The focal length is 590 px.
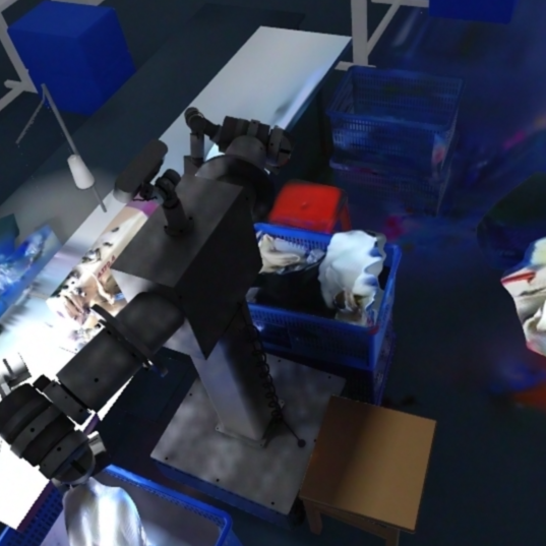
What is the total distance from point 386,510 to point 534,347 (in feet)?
3.244

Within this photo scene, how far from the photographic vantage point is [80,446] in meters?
1.217

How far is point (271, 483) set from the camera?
190.9 centimetres

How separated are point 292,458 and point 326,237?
849 millimetres

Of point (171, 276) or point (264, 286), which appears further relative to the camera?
point (264, 286)

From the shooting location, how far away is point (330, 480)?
1.860 m

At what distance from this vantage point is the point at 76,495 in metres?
1.872

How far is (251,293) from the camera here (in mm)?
2304

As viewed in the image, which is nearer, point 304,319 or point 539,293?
point 304,319

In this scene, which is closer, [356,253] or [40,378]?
[40,378]

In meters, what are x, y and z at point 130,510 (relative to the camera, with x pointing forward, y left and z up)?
(1.818, 0.433, -0.725)

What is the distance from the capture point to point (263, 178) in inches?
60.27

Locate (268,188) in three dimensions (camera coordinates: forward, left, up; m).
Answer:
(1.551, 0.010, 0.220)

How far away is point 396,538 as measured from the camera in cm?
182.1

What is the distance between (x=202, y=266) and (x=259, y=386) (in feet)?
2.189

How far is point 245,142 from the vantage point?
1645mm

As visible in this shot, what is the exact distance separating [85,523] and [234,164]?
47.59 inches
